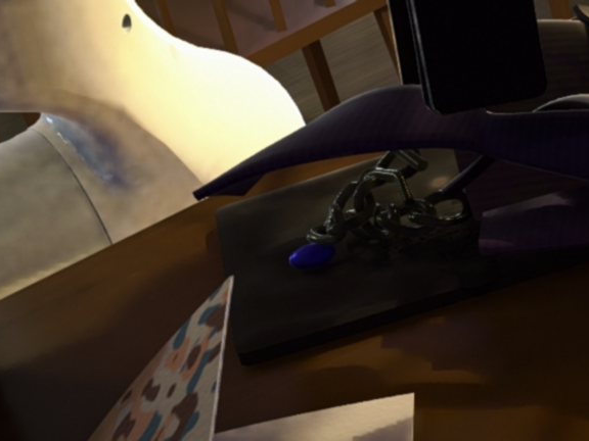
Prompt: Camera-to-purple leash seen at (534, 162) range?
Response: About 40 centimeters

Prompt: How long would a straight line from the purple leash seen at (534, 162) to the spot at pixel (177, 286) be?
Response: About 9 centimeters

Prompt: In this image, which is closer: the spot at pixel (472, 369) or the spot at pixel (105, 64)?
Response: The spot at pixel (472, 369)

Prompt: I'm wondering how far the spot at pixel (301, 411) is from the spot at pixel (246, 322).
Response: About 3 centimeters

